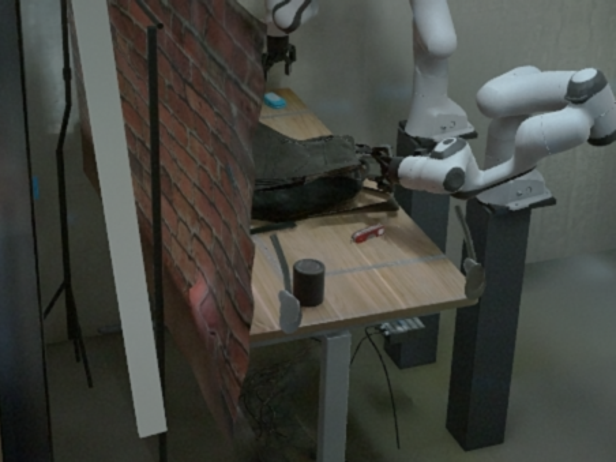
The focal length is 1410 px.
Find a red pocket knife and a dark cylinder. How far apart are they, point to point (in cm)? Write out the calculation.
Red pocket knife: pixel (360, 237), depth ≈ 394.3 cm
Dark cylinder: pixel (304, 278), depth ≈ 360.0 cm
Offset in the image plane ≈ 19.8 cm
Depth offset = 394.3 - 360.0 = 34.3 cm
Total distance = √(offset in the image plane² + depth offset²) = √(19.8² + 34.3²) = 39.6 cm
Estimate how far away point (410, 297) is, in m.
3.695
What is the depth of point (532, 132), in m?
3.715
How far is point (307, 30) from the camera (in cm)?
485.4
